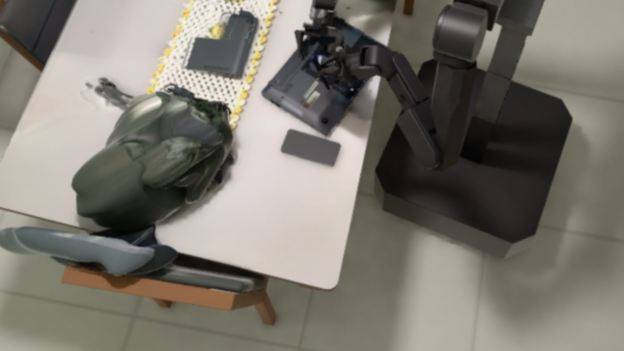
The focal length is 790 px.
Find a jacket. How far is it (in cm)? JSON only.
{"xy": [82, 248], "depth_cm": 191.7}
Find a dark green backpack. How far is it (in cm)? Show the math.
Location: (174, 167)
Edge pixels: (138, 228), (174, 84)
Apparent span = sqrt((174 - 138)**2 + (228 - 84)**2) = 148 px
Real span ~ 40.5 cm
Depth = focal length * real span / apparent span = 790 * 40.5 / 148 = 216.2 cm
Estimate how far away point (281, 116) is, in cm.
234.9
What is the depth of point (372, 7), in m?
2.548
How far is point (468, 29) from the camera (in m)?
1.871
